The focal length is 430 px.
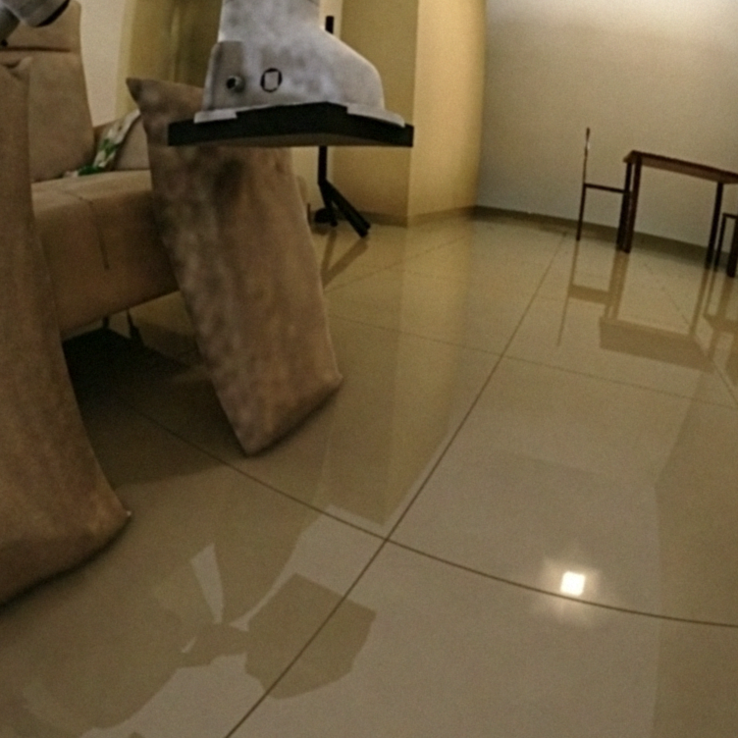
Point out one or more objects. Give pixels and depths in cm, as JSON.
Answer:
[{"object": "pillow", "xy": [240, 271], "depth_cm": 51.1}]

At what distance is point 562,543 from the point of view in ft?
1.497

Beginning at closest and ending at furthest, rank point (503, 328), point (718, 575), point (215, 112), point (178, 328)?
point (215, 112) → point (718, 575) → point (178, 328) → point (503, 328)

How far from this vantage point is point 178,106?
1.295 feet

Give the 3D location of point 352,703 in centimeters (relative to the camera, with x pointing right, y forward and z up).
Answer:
(-1.5, 29.1, -29.0)

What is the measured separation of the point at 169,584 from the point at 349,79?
0.525 metres

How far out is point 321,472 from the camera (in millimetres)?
577

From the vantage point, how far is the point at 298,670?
0.317 meters

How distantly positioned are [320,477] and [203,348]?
0.231 metres

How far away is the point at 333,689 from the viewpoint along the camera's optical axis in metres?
0.302

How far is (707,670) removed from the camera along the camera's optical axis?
0.260 m

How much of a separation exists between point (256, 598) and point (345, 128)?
0.447m

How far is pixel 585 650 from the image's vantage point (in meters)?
0.322

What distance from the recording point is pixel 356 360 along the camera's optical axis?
90.0cm

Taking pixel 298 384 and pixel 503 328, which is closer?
pixel 298 384

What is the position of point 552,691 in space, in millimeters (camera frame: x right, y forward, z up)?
(161, 288, -300)

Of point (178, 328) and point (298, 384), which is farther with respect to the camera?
point (178, 328)

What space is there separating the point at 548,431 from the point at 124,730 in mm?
705
